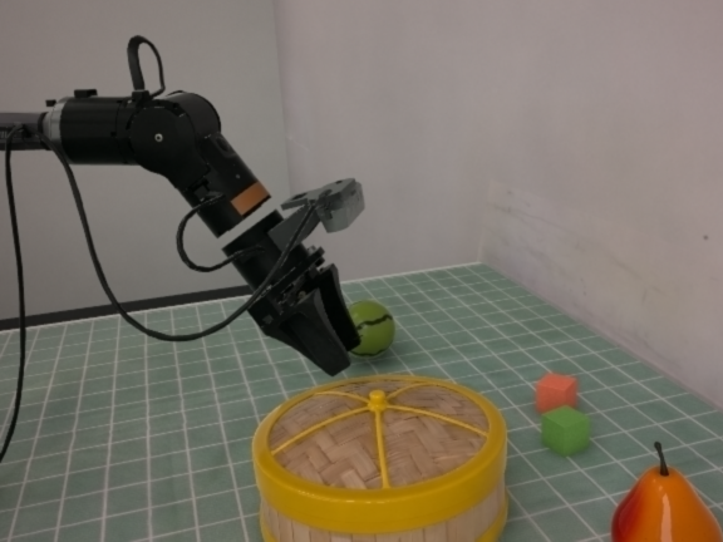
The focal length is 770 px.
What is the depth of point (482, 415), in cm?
68.3
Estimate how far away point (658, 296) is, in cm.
93.0
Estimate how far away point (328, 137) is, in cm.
260.0
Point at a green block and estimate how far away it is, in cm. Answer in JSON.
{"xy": [565, 439], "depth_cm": 75.3}
